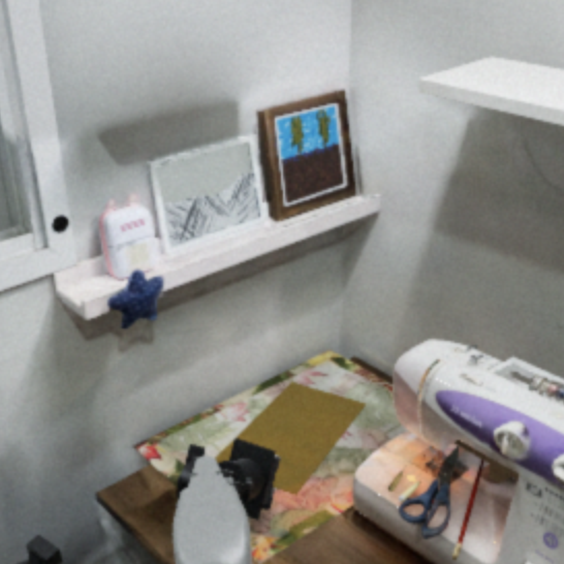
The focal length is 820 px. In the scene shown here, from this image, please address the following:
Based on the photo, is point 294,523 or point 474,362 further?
point 294,523

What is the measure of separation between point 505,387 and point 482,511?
0.637ft

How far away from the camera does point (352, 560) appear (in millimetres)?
1157

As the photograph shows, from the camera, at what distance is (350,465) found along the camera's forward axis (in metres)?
1.331

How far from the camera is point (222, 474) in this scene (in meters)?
1.024

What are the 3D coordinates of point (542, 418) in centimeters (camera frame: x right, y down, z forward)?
(30.8, 16.4, 100.0)

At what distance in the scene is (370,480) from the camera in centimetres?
118.6

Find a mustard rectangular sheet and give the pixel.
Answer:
[279,428]

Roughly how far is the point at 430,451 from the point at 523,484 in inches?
9.41

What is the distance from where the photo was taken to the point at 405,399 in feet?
3.722

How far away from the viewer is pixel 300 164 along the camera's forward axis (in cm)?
136.6

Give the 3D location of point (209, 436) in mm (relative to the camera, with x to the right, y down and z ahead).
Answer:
(-125, 267, 1393)

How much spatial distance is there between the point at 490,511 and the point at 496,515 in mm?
10

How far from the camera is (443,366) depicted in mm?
1094

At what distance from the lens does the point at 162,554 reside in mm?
1160

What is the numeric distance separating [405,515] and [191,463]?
30.0 cm
